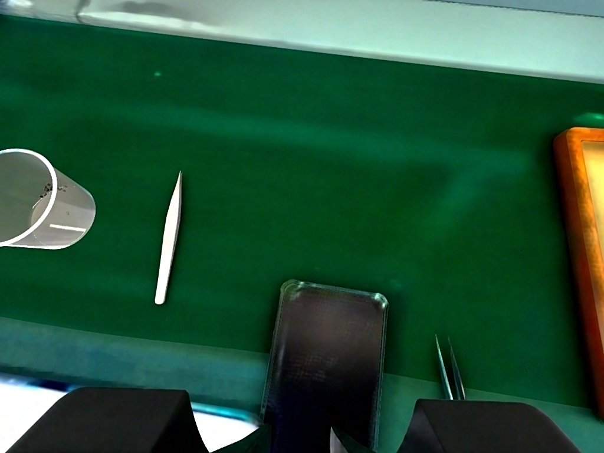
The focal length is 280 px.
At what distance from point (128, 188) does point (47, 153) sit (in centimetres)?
8.8

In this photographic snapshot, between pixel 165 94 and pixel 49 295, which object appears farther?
pixel 165 94

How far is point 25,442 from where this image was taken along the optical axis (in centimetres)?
3.7

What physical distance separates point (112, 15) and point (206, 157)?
19.1 centimetres

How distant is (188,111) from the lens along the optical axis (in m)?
0.268

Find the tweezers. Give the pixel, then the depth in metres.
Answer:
(458, 386), 0.201 metres

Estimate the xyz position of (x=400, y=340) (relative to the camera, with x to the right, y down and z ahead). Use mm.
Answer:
(75, 86, 215)

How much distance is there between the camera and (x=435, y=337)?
0.705 feet

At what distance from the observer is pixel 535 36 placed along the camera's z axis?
274 mm

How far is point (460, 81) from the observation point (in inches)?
10.71

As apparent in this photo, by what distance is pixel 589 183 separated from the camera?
22.9 centimetres

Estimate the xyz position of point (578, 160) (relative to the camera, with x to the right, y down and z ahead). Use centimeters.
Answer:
(22.6, -5.4, 23.1)

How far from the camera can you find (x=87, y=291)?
8.96 inches

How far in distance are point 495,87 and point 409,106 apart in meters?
0.086

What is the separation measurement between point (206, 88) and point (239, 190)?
0.371 feet

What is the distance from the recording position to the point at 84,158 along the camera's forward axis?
257mm

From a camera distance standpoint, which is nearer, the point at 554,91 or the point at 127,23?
the point at 554,91

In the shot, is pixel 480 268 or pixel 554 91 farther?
pixel 554 91
